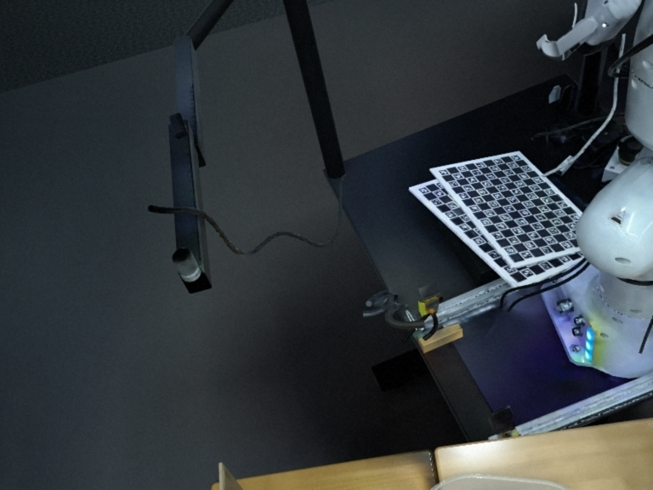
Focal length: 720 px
camera depth of the point at (394, 341): 7 feet
which nearer the point at (292, 328) or the calibration board @ (546, 219): the calibration board @ (546, 219)
the point at (369, 216) range from camera: 5 feet
Euclidean the point at (149, 435)–the calibration board @ (546, 219): 5 feet
straight-line distance the point at (315, 372) to the point at (309, 287): 1 foot
